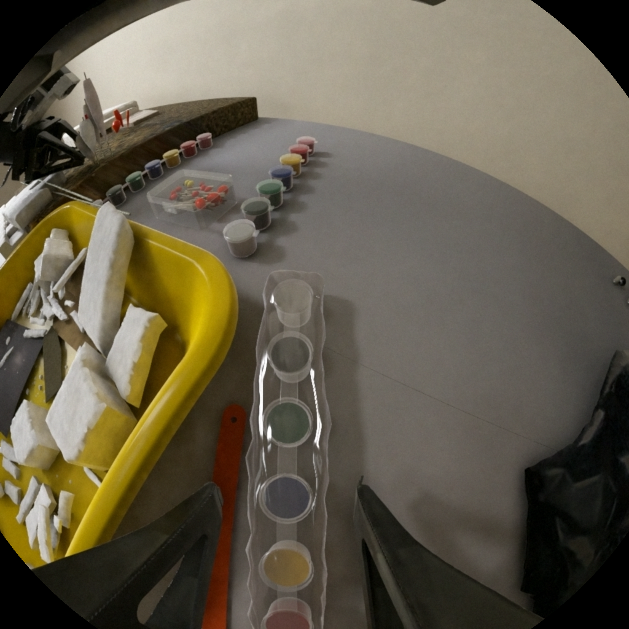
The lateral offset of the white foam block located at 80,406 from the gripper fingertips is 104mm left.
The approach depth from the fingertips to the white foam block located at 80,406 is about 14mm.
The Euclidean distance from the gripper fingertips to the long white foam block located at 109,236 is 160mm.
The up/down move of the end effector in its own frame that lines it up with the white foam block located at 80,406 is 17mm up.
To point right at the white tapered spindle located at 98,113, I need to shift 248mm left and 279mm up.
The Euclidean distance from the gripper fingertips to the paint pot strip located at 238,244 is 153mm.
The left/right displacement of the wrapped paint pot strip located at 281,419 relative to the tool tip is 4mm left.
